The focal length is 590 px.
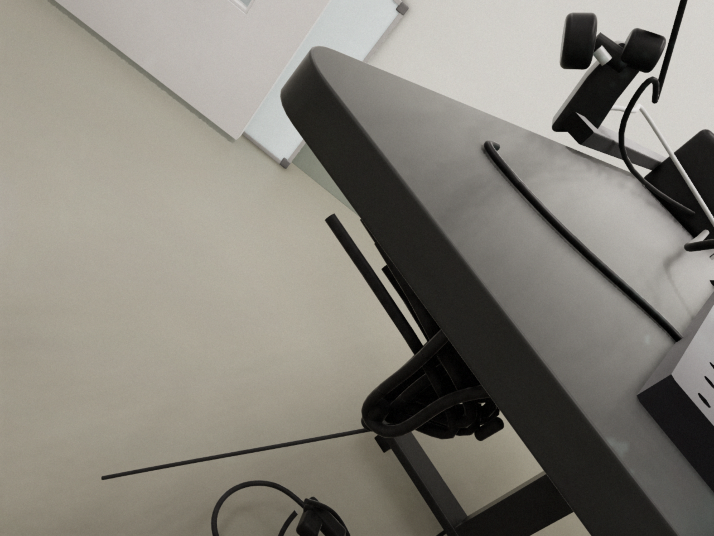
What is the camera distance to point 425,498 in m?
1.24

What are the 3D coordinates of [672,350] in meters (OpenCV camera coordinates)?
(0.131, 0.034, 0.246)

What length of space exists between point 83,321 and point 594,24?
36.97 inches

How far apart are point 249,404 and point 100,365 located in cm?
29.0

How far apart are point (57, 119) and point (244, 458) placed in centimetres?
89.0

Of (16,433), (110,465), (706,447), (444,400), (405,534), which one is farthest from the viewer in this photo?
(405,534)

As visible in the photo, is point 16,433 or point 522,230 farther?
point 16,433

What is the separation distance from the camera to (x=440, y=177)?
20.2 cm

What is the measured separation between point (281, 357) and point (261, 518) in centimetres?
37.5

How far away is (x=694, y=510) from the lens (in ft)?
0.51

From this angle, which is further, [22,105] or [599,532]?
[22,105]

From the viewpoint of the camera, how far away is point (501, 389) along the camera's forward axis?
162 millimetres

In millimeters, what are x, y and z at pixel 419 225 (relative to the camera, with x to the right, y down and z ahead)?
(18, -12, 173)

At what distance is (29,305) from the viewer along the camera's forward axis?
1.00 meters

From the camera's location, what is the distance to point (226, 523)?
0.97m

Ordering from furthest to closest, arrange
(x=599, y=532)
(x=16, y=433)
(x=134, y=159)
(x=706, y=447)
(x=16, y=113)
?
(x=134, y=159), (x=16, y=113), (x=16, y=433), (x=706, y=447), (x=599, y=532)

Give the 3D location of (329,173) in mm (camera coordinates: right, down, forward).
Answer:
(-9, -30, 190)

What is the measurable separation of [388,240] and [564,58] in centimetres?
35.4

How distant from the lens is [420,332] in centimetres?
175.4

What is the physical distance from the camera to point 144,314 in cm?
114.7

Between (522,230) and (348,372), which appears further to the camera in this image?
(348,372)

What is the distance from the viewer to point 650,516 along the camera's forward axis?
0.14m

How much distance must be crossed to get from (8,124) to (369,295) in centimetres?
97.6
